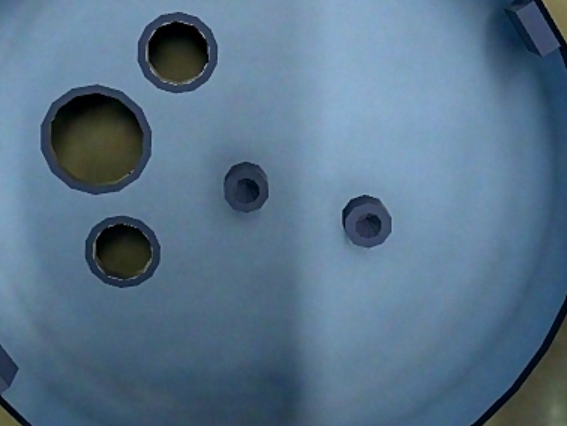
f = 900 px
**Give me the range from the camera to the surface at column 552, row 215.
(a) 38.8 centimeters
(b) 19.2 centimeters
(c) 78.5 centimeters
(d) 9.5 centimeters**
(d) 9.5 centimeters

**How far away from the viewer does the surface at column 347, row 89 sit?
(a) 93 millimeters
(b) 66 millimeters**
(a) 93 millimeters

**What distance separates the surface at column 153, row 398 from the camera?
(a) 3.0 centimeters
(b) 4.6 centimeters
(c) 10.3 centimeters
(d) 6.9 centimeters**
(c) 10.3 centimeters

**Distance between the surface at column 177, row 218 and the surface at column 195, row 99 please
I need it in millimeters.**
13 millimeters.

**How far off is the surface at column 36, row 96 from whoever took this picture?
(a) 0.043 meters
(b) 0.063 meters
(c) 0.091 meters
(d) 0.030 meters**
(c) 0.091 meters

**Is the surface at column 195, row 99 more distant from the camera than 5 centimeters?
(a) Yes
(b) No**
(a) Yes

